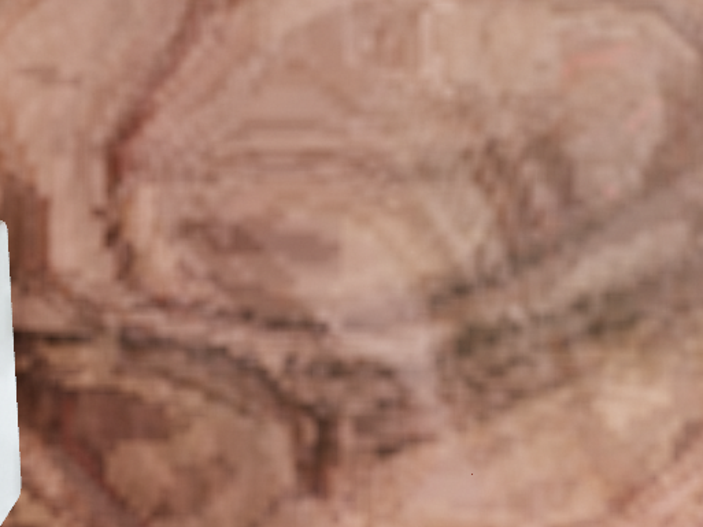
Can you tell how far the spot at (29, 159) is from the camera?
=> 15.1 cm.
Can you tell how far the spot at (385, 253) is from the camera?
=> 14.7 cm.
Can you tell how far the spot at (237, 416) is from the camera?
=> 14.9 cm.
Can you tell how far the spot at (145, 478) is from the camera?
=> 15.5 cm.
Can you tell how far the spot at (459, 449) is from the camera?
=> 15.1 cm.
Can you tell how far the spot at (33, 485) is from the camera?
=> 15.9 cm.
